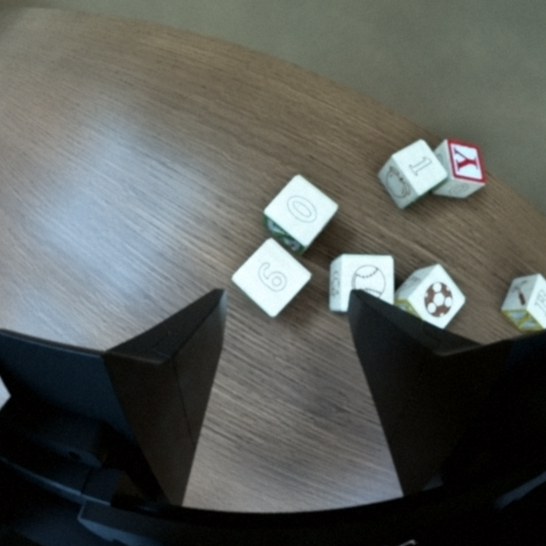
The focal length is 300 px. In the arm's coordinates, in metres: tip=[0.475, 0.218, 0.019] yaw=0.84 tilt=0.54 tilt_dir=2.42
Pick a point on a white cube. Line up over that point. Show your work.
White cube: pixel (277, 283)
Going straight down, the gripper lands at: (281, 303)
Error right in the picture: about -0.002 m
Error up in the picture: about 0.010 m
Picture right, in the arm's axes = (cos(yaw), sin(yaw)) = (cos(0.84), sin(0.84)) = (0.667, 0.745)
Picture up, in the arm's axes = (-sin(yaw), cos(yaw)) = (-0.745, 0.667)
Move = error right * picture right + error up * picture up = -0.002 * (0.667, 0.745) + 0.010 * (-0.745, 0.667) = (-0.009, 0.005) m
Target = tip + move = (0.475, 0.218) + (-0.009, 0.005) = (0.466, 0.223) m
Distance to move = sqrt((-0.009)^2 + 0.005^2) = 0.010 m
Already lined up (within 0.02 m)? 0.010 < 0.02, so yes
